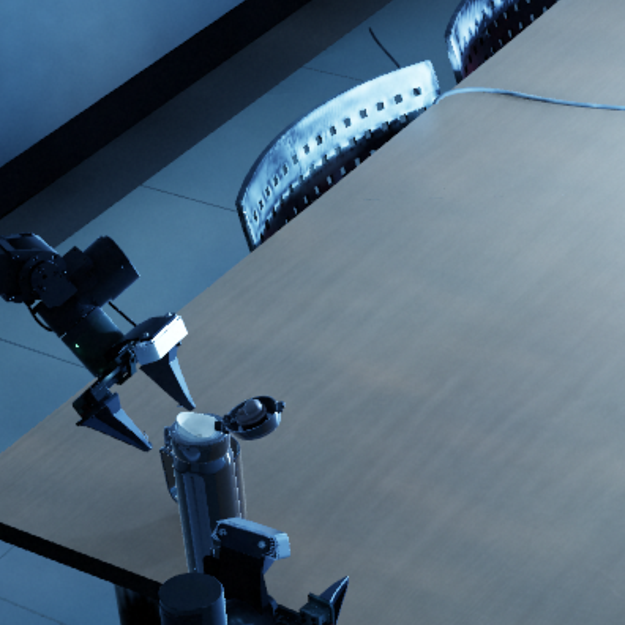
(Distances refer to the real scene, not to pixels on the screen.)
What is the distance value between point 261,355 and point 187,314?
14.9 cm

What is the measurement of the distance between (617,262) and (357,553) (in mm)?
677

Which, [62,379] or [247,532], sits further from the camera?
[62,379]

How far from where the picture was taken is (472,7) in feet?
12.196

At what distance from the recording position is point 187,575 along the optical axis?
2221 millimetres

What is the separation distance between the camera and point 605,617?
2.496 m

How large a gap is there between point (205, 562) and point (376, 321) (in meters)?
0.746

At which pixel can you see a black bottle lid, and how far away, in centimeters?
(243, 425), 246.7 centimeters

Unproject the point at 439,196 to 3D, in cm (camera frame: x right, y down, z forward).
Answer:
(17.6, -16.1, 328.6)

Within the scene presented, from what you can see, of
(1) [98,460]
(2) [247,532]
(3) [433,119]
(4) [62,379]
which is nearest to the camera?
(2) [247,532]

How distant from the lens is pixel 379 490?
8.922 feet

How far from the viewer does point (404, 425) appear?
2825 mm

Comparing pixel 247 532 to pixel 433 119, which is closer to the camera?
pixel 247 532

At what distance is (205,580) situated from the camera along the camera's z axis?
221.3 centimetres

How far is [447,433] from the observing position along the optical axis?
2.805m

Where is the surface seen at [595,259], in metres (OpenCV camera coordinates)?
(0.371, -0.069, 3.110)

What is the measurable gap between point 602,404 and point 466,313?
27.0cm

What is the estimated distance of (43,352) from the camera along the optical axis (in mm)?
4424
